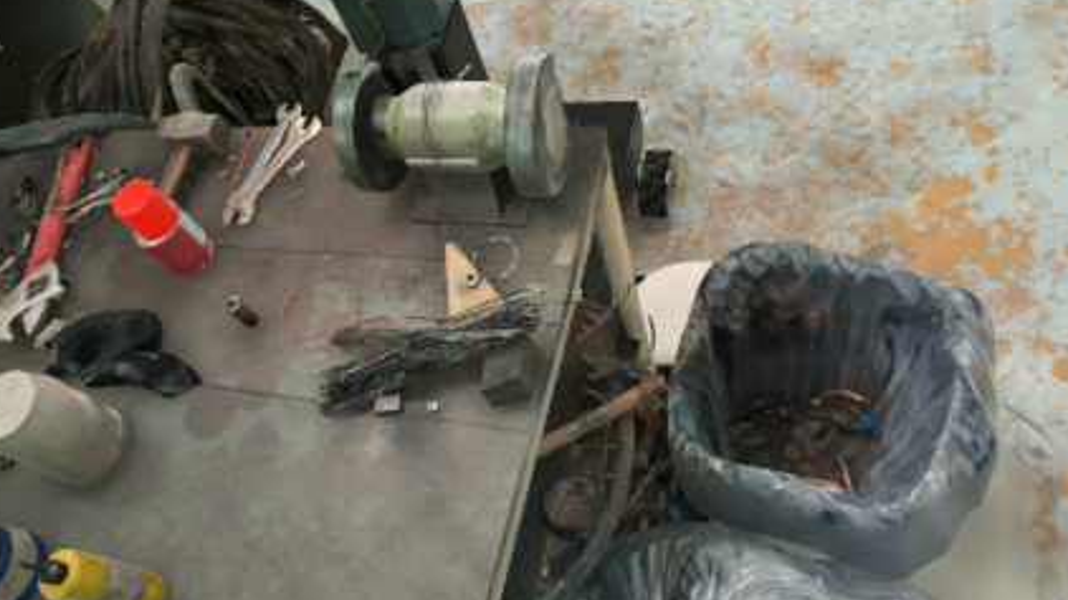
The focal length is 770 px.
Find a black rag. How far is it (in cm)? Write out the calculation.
Position in the image: (82, 345)
Opposite edges: (119, 384), (129, 309)
Size in the image = sqrt((129 - 119)**2 + (384 - 309)**2) = 76 px
Actual size ~ 10.3 cm
Depth = focal length * actual size / size in the image = 770 * 10.3 / 76 = 104.4 cm
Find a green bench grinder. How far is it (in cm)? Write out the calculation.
Position in the image: (482, 125)
Opposite edges: (337, 149), (573, 137)
Size in the image = sqrt((573 - 337)**2 + (149 - 137)**2) = 236 px
Actual size ~ 26.5 cm
Depth = focal length * actual size / size in the image = 770 * 26.5 / 236 = 86.5 cm
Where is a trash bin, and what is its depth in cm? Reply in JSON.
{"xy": [823, 370], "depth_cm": 143.6}
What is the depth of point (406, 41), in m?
0.93
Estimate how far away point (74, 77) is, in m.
1.90
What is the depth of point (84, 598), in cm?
77.1
